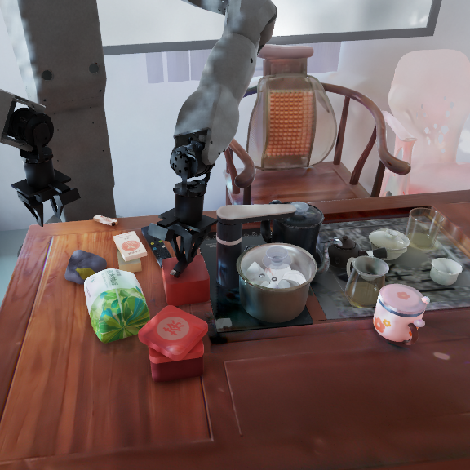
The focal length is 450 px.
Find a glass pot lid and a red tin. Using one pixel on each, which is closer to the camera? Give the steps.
Glass pot lid: at (299, 269), depth ≈ 91.2 cm
Red tin: at (175, 367), depth ≈ 78.5 cm
Depths: 78.5 < 91.2
Closer: red tin
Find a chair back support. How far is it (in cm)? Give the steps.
Position in the image: (277, 127)
Edge pixels: (290, 77), (292, 168)
Span in pixels = √((292 - 290)² + (168 - 77)²) = 91 px
Actual span ≈ 40.6 cm
Distance from the camera = focal length × actual span / span in pixels = 450 × 40.6 / 91 = 200.8 cm
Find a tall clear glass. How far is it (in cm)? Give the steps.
Position in the image: (418, 228)
Edge pixels: (418, 248), (428, 208)
Span in pixels = √((428 - 418)² + (248 - 208)²) = 41 px
Actual span ≈ 11.0 cm
Distance from the camera = focal length × actual span / span in pixels = 450 × 11.0 / 41 = 120.7 cm
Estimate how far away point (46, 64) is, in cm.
111.0
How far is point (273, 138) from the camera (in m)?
2.006
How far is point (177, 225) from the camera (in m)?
0.900
